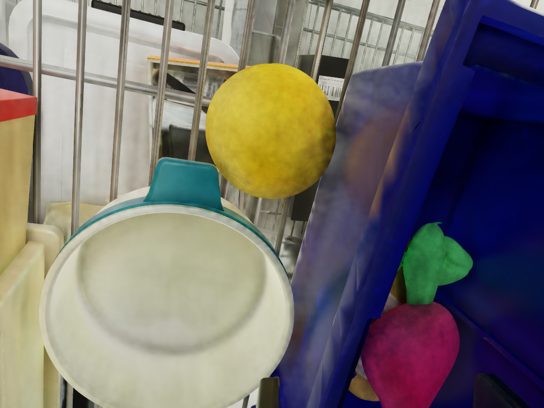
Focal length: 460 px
How wide do my fingers need to spread to hold the yellow round fruit? In mm, please.
62 millimetres
will need to grip the white pot, how wide is it
In mm, please.
126 millimetres
The white pot or the plush vegetable, farther from camera?
The white pot
Checking: how far is the yellow round fruit from my camera right now? In mm, please.
202 millimetres
